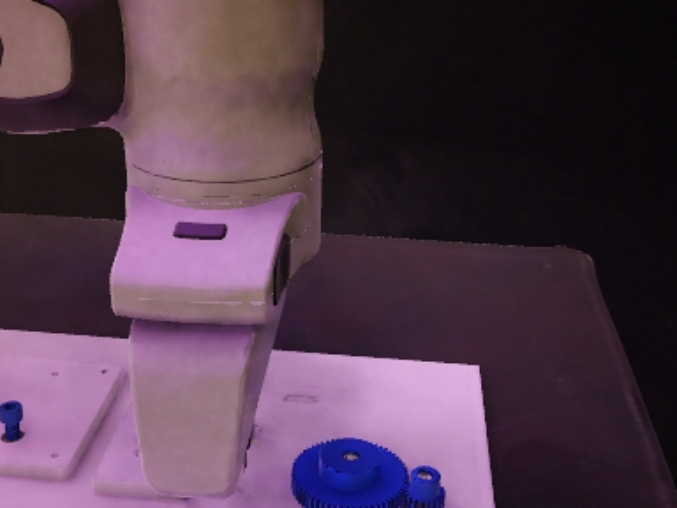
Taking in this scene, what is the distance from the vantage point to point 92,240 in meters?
0.830

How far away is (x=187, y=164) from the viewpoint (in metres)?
0.395

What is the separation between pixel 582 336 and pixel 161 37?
1.407 ft

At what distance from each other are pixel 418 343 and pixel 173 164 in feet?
1.083

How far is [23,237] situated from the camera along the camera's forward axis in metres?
0.830

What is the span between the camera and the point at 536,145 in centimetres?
112.7

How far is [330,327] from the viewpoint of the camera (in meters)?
0.702

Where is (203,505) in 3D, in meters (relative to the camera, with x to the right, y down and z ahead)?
(-0.070, 0.130, 0.501)

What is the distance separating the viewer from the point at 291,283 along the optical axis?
768mm

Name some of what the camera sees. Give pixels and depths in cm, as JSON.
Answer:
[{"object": "small blue gear", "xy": [420, 487], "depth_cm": 49.5}, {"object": "small blue bolt", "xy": [14, 413], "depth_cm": 52.2}]

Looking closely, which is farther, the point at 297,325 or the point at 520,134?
the point at 520,134

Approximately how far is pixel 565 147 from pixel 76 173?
888 millimetres

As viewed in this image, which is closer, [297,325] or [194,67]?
[194,67]

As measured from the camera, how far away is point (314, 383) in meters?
0.617

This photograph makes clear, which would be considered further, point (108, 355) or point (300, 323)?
point (300, 323)

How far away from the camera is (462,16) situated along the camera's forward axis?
1135mm

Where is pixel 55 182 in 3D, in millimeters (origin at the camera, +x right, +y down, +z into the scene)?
(-494, -125, 1677)

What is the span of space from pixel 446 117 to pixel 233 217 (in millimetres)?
827
